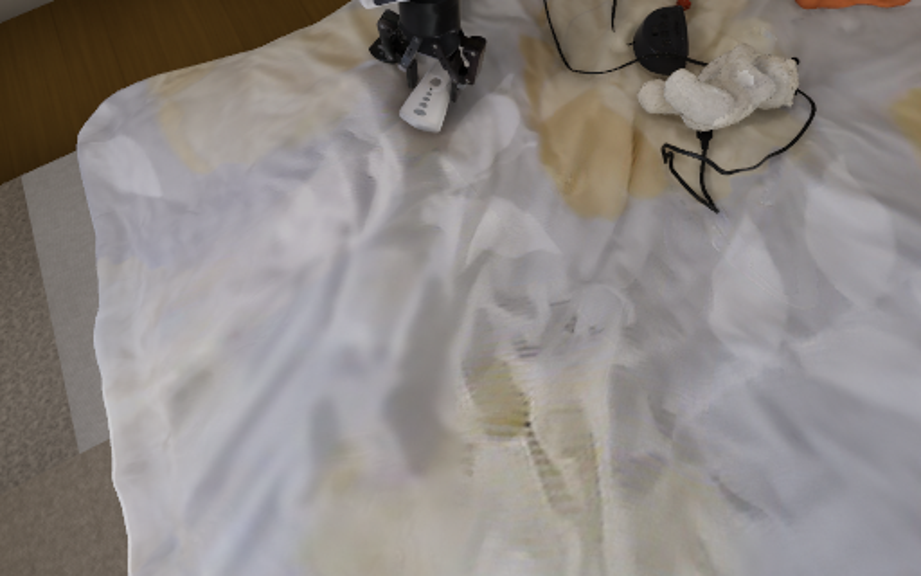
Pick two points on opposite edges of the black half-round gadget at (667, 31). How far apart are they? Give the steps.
Physical span ≈ 6.9 cm
Edge pixels: (635, 31), (686, 31)
Span in the image = 686 − 635 = 51 px
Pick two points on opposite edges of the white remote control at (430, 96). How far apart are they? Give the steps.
Physical span ≈ 5.5 cm
Edge pixels: (415, 86), (447, 107)
Span in the image = √((447 − 415)² + (107 − 86)²) = 38 px
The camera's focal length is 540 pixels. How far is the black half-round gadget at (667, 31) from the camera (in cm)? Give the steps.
Depth = focal length × physical span / span in the image = 540 × 6.9 / 51 = 73.1 cm
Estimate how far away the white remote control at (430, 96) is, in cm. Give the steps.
Depth = focal length × physical span / span in the image = 540 × 5.5 / 38 = 78.2 cm
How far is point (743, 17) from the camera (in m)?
0.768
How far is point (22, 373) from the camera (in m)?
1.413
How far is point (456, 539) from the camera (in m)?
0.538
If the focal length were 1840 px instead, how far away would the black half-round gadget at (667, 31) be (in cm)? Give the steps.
Depth = focal length × physical span / span in the image = 1840 × 6.9 / 51 = 248.9 cm
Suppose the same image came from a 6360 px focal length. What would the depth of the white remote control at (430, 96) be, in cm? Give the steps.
Depth = focal length × physical span / span in the image = 6360 × 5.5 / 38 = 920.5 cm
